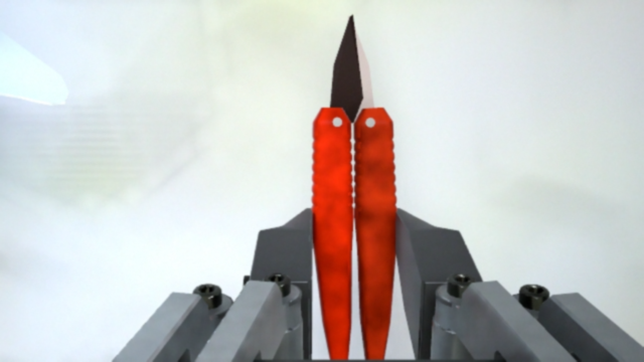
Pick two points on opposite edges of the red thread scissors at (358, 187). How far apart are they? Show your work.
True span ~ 2.3 cm
Endpoints: (311, 187), (396, 187)
Span in the image = 396 - 311 = 85 px
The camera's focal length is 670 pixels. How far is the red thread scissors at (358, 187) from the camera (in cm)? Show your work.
Distance from the camera = focal length * true span / span in the image = 670 * 2.3 / 85 = 18.1 cm
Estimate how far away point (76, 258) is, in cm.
25.5
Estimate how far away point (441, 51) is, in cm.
23.4
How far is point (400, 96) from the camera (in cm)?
23.4
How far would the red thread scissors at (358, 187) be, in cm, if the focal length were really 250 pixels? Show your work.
Distance from the camera = focal length * true span / span in the image = 250 * 2.3 / 85 = 6.8 cm
